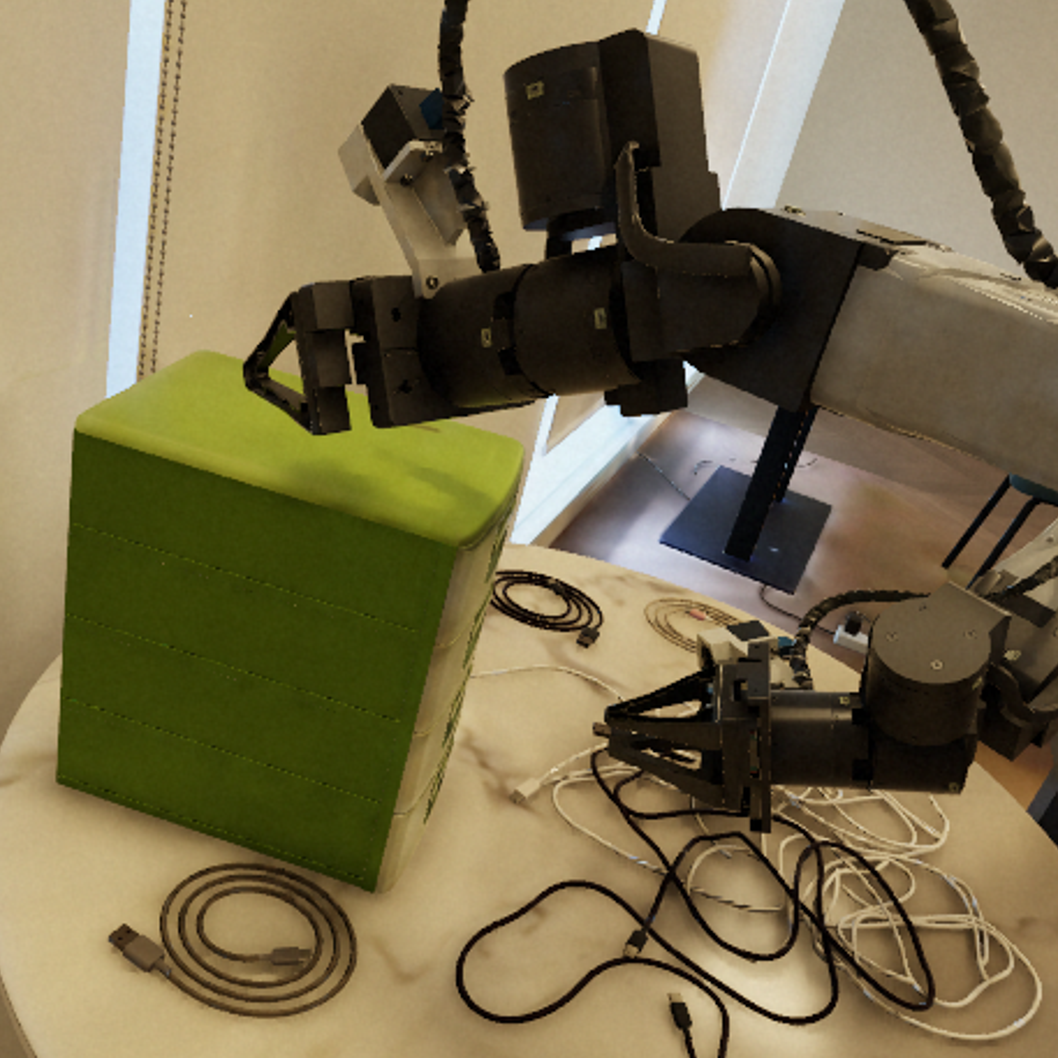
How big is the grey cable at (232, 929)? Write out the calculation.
Actual size ≈ 11.6 cm
Edges: (167, 897), (344, 986)
Size in the image = sqrt((344 - 167)^2 + (986 - 897)^2) = 198 px
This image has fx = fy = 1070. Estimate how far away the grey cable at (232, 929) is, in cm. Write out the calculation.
Distance = focal length * actual size / size in the image = 1070 * 11.6 / 198 = 62.7 cm
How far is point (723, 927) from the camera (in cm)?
69.9
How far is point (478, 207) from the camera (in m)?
0.460
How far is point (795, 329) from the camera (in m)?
0.350
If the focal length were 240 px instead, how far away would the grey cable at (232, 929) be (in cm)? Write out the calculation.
Distance = focal length * actual size / size in the image = 240 * 11.6 / 198 = 14.1 cm
